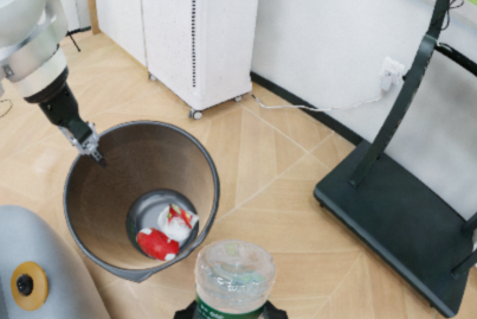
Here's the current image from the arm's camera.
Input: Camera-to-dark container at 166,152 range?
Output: Its depth is about 40.5 centimetres.
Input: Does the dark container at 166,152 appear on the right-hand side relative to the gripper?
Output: No.
